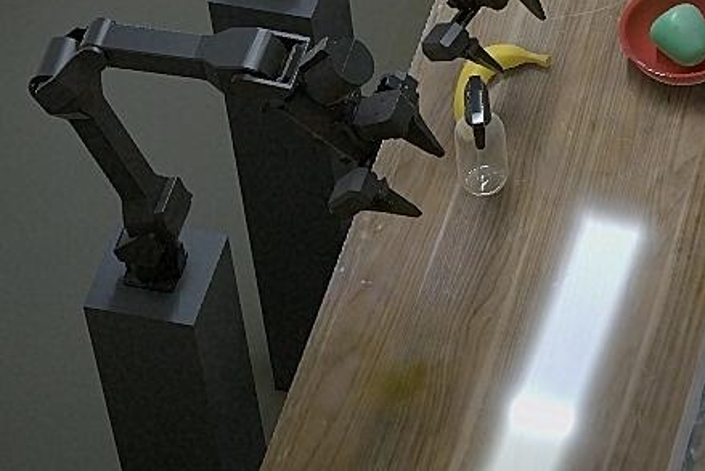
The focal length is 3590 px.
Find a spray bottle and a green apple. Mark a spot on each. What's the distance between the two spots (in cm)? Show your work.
Spray bottle: pixel (479, 164), depth: about 437.0 cm
Green apple: pixel (684, 42), depth: about 450.7 cm
Offset in the image plane: about 29.2 cm
Depth offset = 450.7 - 437.0 = 13.7 cm
Total distance = sqrt(offset in the image plane^2 + depth offset^2) = sqrt(29.2^2 + 13.7^2) = 32.3 cm
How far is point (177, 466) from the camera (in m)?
4.56
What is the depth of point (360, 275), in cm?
435.2
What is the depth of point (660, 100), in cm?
452.0
